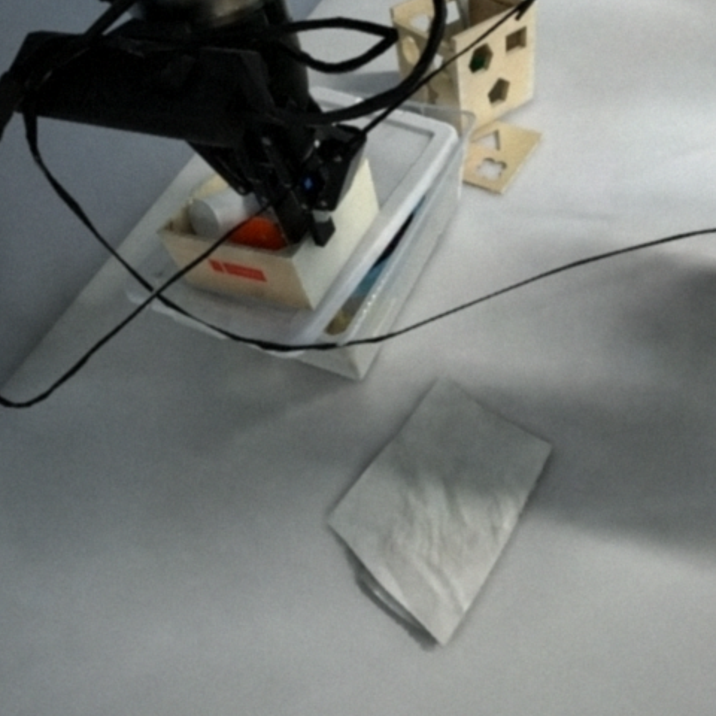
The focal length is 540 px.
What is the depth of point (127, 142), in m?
0.69
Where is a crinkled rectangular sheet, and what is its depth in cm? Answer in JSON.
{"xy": [445, 525], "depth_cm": 45.1}
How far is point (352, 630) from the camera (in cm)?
41.7
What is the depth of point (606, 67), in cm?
84.9
